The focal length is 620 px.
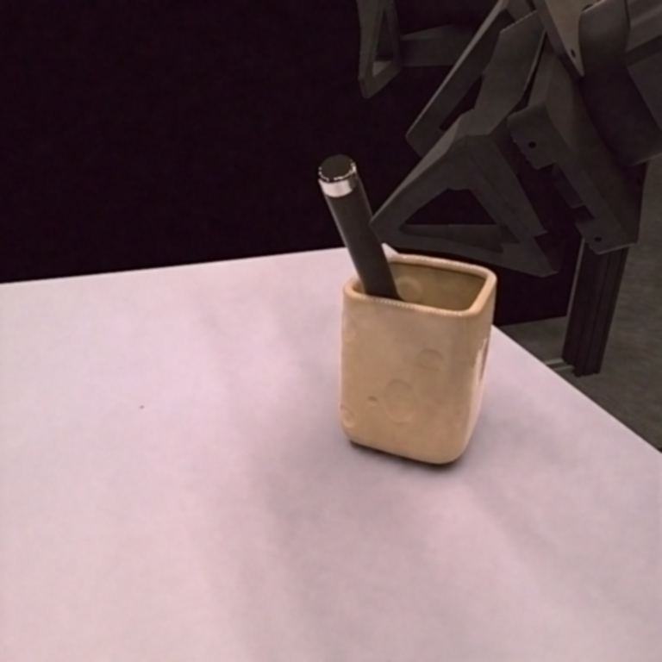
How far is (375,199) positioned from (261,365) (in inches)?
43.52

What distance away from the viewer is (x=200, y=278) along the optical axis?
0.68 metres

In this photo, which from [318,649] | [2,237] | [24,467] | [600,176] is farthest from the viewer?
[2,237]

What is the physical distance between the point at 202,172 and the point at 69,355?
37.62 inches

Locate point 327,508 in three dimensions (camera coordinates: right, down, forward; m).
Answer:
(-0.002, 0.103, 0.360)

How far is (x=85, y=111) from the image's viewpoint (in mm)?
1259

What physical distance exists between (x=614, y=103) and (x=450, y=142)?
0.172 ft

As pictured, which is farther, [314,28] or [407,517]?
[314,28]

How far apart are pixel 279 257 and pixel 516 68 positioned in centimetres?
54.0

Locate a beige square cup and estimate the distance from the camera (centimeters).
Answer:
(424, 409), 36.8 centimeters

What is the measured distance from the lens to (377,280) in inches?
13.56

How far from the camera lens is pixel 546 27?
0.19m

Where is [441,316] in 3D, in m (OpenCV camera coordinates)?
(0.060, -0.008, 0.340)

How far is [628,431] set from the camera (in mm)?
429

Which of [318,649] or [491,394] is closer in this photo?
[318,649]

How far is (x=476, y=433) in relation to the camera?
1.408ft

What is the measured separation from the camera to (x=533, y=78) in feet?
0.68

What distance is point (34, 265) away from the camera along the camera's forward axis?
4.354ft
